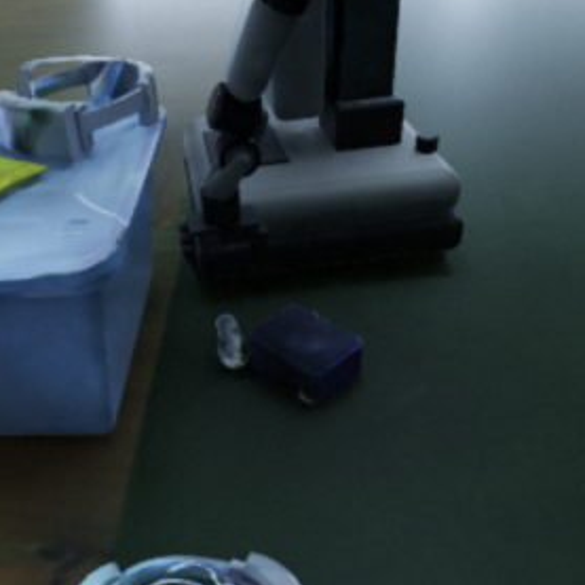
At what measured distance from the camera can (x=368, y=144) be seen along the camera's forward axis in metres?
1.326

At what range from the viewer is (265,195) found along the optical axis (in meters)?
1.188

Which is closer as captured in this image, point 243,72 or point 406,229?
point 243,72

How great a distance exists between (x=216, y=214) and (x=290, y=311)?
21.7 centimetres

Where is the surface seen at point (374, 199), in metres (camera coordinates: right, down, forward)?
(0.139, -0.160, 1.214)

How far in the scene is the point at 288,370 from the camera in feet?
3.303

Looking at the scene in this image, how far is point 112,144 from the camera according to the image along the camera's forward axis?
1.020m

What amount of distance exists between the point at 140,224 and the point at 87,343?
0.324m

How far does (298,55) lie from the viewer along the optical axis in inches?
47.34

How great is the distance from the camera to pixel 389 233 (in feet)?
4.109

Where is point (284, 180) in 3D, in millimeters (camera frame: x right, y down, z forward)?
(-18, -199, 1225)

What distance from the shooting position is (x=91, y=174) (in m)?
0.930

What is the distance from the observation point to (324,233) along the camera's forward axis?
1239 millimetres

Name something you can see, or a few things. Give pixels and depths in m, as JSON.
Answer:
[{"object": "light blue storage box", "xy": [91, 334], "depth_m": 0.820}, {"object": "controller", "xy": [233, 357], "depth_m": 1.057}, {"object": "dark purple block", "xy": [315, 364], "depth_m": 0.982}]

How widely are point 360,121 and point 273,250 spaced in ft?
0.976

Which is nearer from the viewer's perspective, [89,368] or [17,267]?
[17,267]

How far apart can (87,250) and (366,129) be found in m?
0.718

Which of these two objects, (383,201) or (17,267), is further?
(383,201)
